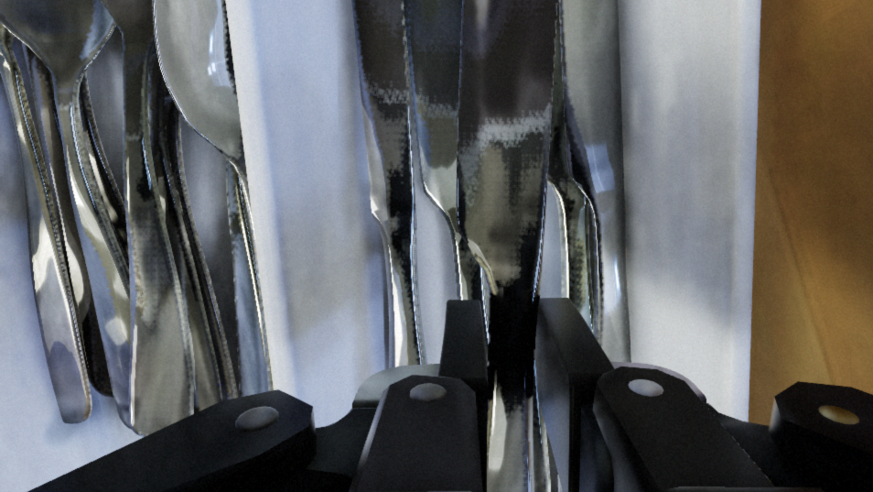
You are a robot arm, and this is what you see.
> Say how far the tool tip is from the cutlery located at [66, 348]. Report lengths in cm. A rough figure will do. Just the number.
13
